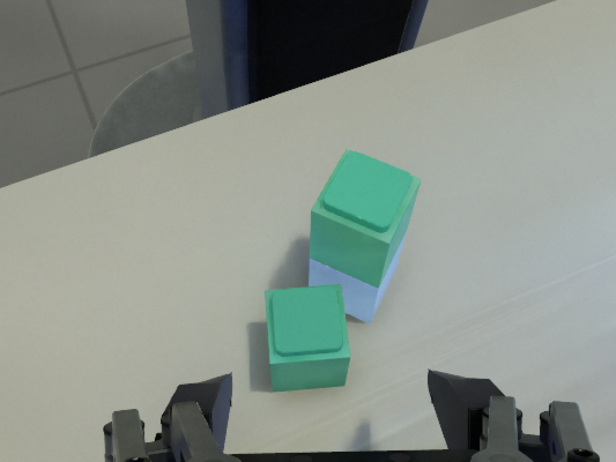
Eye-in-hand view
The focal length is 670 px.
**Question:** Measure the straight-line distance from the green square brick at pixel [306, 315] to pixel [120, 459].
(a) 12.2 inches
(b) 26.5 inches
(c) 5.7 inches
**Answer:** c

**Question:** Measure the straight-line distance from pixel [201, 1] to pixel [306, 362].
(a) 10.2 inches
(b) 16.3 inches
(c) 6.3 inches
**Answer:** b

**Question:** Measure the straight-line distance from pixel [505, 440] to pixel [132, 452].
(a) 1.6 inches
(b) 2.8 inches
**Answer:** b

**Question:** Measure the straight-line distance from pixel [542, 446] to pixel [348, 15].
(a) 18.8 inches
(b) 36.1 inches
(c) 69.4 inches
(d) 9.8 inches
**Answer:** a

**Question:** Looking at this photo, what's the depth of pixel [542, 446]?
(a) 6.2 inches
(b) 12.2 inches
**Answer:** a

